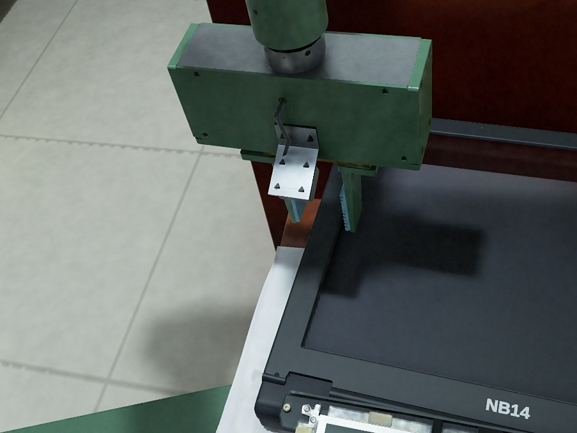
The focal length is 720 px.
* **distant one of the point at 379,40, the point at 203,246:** The point at 203,246
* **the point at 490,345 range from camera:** 49 cm
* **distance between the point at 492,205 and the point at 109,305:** 110 cm
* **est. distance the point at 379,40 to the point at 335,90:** 4 cm
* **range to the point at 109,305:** 150 cm
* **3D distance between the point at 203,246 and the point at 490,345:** 112 cm
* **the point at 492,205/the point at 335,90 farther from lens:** The point at 492,205
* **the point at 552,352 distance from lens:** 48 cm
